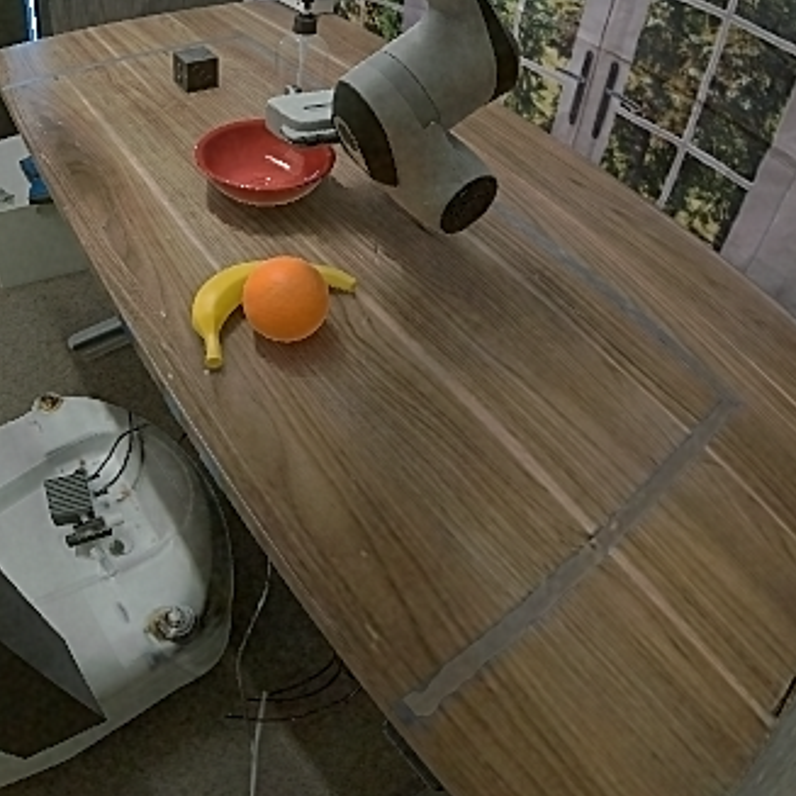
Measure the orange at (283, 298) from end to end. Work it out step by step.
Real size ≈ 7.3 cm
Endpoints: (243, 298), (328, 298)
Size in the image = 328 - 243 = 85 px
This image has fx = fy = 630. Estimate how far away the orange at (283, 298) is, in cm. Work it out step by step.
Distance from the camera = focal length × real size / size in the image = 630 × 7.3 / 85 = 54.1 cm
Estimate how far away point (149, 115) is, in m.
0.858
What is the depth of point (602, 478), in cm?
49.5
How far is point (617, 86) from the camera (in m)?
0.820
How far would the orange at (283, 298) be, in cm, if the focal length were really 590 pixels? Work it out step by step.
Distance from the camera = focal length × real size / size in the image = 590 × 7.3 / 85 = 50.7 cm
